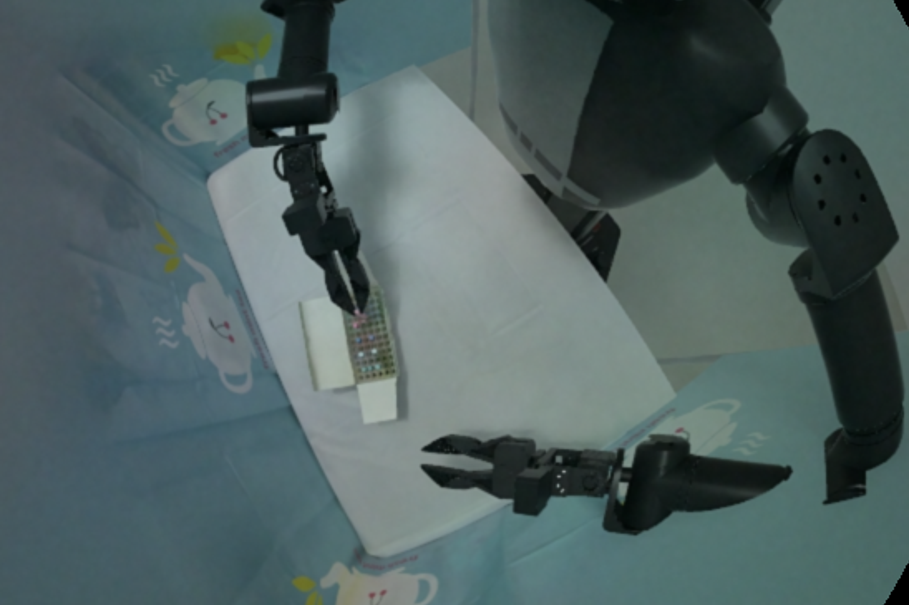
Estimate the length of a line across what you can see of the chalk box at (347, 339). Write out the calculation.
Real size ~ 16.6 cm
Opposite edges: (305, 348), (392, 330)
Size in the image = sqrt((392 - 305)**2 + (348 - 330)**2) = 89 px
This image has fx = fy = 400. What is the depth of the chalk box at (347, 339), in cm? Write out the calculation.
Depth = focal length * real size / size in the image = 400 * 16.6 / 89 = 74.6 cm
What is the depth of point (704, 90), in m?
0.194
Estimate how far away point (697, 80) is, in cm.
19.2
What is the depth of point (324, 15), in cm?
49.8
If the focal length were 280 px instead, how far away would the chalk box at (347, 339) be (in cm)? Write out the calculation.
Depth = focal length * real size / size in the image = 280 * 16.6 / 89 = 52.2 cm
